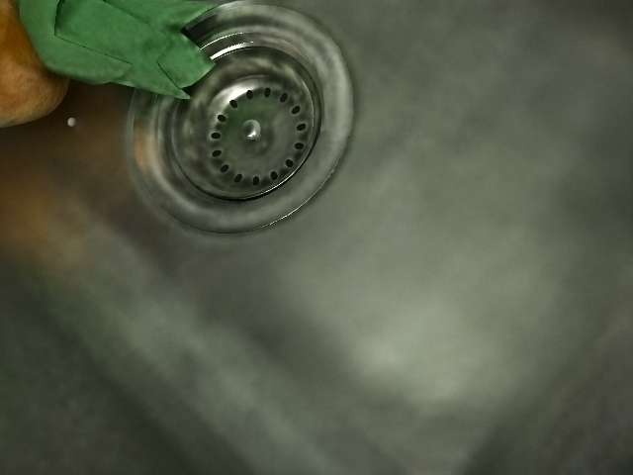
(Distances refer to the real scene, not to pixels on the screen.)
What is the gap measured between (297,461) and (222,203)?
11.7 cm

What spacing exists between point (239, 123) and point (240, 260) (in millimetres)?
87

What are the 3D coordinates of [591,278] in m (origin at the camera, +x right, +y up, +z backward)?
(0.097, -0.014, -0.140)

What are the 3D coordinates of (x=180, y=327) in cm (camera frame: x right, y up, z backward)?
(-5.9, -3.9, -17.2)

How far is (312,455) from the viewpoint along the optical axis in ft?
0.491

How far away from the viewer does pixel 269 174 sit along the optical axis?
0.211 m

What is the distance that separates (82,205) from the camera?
19.9 centimetres

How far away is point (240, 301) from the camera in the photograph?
6.77 inches

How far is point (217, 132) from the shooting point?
222 millimetres

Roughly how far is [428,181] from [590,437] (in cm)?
10.2

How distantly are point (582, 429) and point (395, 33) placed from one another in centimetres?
16.6

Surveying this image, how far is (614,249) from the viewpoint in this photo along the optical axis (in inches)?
5.50

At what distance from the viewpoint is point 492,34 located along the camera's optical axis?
0.532 feet

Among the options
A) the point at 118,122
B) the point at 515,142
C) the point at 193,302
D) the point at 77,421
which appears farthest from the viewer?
the point at 118,122

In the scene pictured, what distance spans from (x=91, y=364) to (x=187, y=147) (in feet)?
0.379

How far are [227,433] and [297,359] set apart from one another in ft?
0.122

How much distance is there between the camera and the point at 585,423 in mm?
129

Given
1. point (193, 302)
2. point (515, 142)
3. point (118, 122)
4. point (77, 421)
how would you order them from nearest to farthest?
point (77, 421) < point (515, 142) < point (193, 302) < point (118, 122)

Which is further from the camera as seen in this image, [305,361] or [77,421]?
[305,361]

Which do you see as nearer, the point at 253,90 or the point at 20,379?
the point at 20,379

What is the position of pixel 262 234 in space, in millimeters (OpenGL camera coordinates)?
(-24, 2, -176)

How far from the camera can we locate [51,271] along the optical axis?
17.7 cm

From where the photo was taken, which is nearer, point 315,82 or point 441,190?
point 441,190
